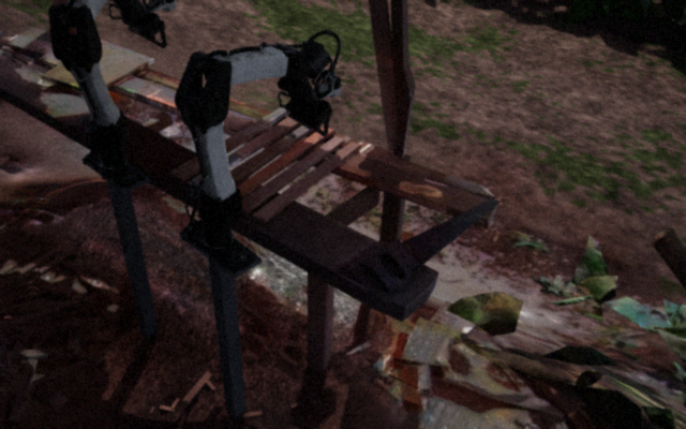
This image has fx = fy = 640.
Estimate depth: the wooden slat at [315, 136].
202 cm
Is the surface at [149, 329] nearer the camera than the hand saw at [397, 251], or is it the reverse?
The hand saw at [397, 251]
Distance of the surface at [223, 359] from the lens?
176 cm
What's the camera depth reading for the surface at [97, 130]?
168 cm
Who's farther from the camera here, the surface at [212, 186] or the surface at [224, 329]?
The surface at [224, 329]
